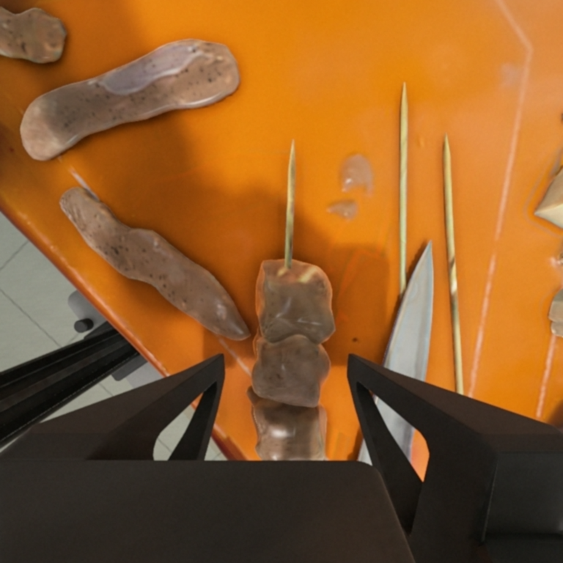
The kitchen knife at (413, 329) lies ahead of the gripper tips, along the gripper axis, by 2.1cm.
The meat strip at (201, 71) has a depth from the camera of 12.2cm.
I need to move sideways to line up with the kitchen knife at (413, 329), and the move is 7.9cm right.
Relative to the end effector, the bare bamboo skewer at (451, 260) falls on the right.
